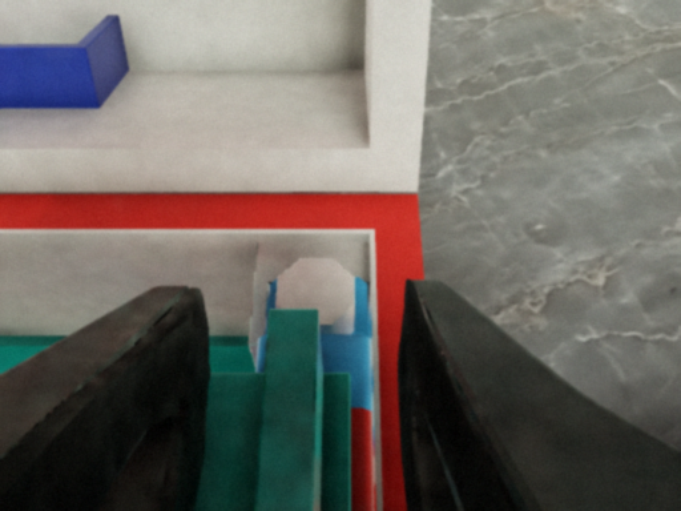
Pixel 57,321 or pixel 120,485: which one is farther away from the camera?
Pixel 57,321.
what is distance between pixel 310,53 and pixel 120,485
Approximately 12.0 cm.
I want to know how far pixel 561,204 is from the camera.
Approximately 22.8 cm.
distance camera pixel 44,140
Approximately 13.1 cm.
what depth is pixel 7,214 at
Approximately 13.1 cm.
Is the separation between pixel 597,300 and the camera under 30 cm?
Yes.
